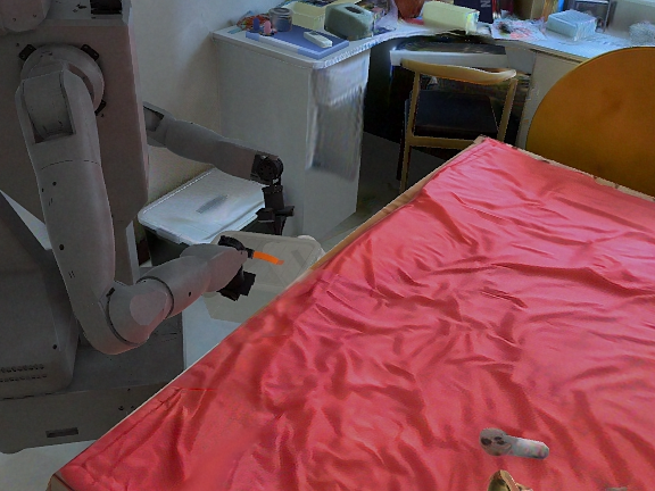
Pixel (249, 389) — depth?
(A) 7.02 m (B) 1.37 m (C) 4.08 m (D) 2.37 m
(B) 1.37 m
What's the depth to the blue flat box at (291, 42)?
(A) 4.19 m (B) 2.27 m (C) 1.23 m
(B) 2.27 m
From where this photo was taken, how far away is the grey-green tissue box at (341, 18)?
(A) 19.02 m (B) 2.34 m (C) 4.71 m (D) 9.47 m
(B) 2.34 m
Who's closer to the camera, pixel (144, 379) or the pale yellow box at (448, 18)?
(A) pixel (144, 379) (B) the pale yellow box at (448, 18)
(A) pixel (144, 379)
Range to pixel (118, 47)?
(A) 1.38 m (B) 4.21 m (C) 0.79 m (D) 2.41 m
(A) 1.38 m
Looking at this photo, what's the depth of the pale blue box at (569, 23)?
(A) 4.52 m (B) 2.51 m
(B) 2.51 m
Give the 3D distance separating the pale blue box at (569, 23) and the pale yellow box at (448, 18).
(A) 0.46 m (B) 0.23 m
(A) 0.46 m
